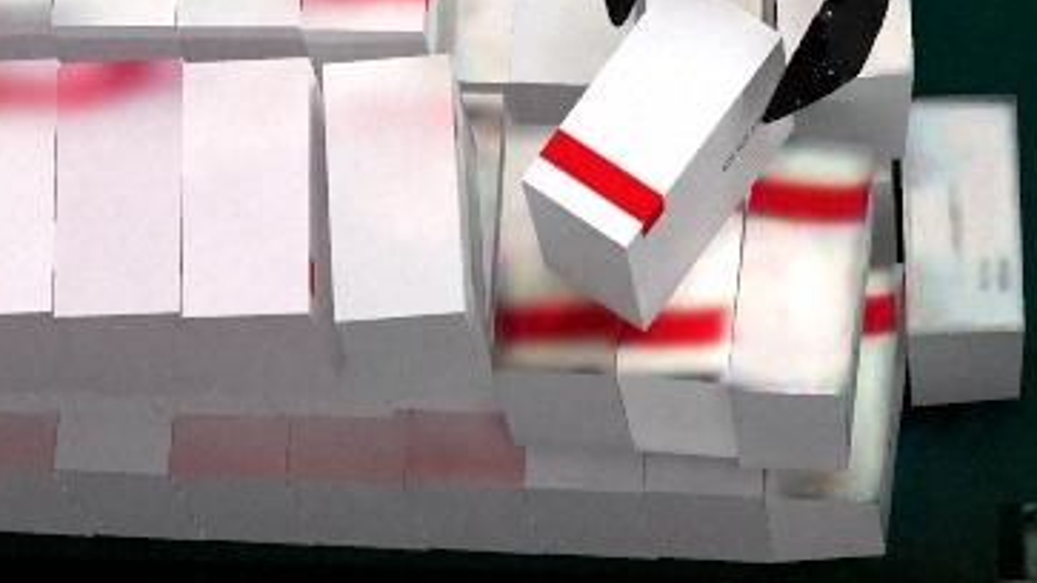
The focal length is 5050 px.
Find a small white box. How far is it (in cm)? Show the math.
Location: (967, 295)
Endpoints: (906, 251), (1022, 247)
Size in pixels = √((1022 − 906)² + (251 − 247)²) = 116 px
Actual size ≈ 6.0 cm
Depth = focal length × actual size / size in pixels = 5050 × 6.0 / 116 = 261.2 cm
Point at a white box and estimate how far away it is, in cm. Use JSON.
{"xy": [795, 272], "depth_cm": 251.6}
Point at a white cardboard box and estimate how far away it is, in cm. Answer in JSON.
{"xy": [647, 232], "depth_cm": 241.2}
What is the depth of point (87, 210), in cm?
244.8
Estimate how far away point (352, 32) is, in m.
2.466
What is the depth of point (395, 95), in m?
2.445
